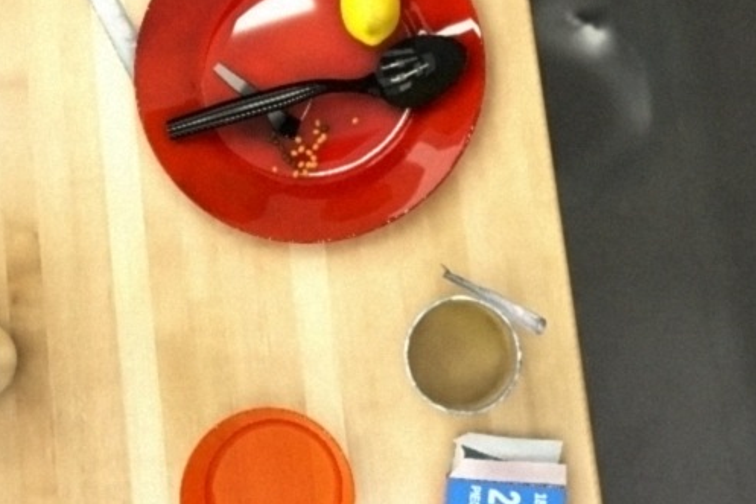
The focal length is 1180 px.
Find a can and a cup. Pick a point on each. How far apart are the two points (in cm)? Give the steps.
Can: at (475, 338), depth: about 85.2 cm
Cup: at (6, 366), depth: about 83.0 cm
Gap in the image plane: about 33.3 cm
Depth gap = 85.2 - 83.0 = 2.2 cm
Straight-line distance = sqrt(gap in the image plane^2 + depth gap^2) = sqrt(33.3^2 + 2.2^2) = 33.4 cm
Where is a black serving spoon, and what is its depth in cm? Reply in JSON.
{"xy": [412, 78], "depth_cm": 88.0}
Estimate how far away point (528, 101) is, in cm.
88.3
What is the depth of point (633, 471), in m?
1.82
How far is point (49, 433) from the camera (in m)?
0.85
